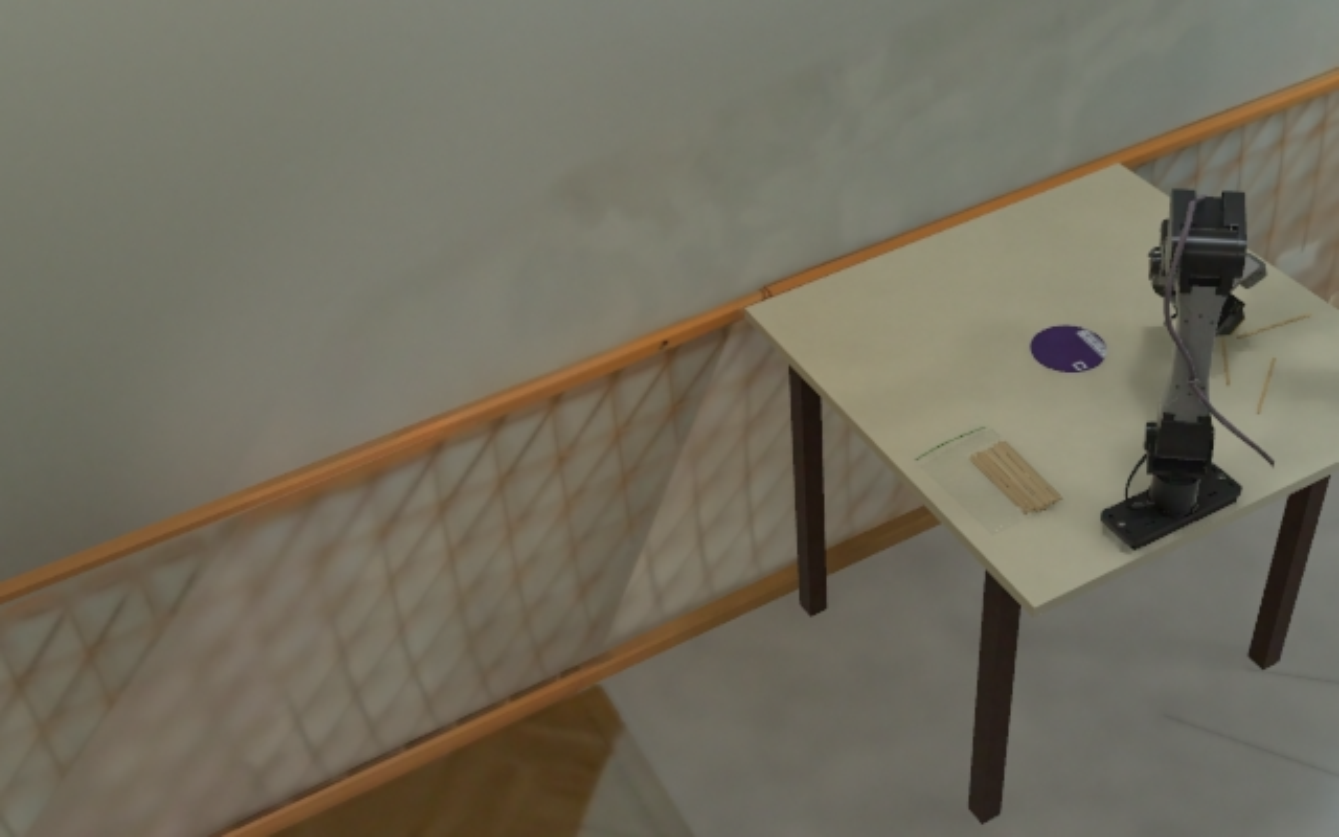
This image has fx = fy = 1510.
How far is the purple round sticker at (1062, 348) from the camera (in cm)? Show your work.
True size ≈ 12.1 cm
Endpoints: (1029, 348), (1106, 348)
Apparent size = 1106 − 1029 = 77 px
Depth = focal length × true size / apparent size = 1510 × 12.1 / 77 = 237.3 cm
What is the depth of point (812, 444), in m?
2.71
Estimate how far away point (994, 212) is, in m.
2.71
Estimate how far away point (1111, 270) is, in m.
2.55
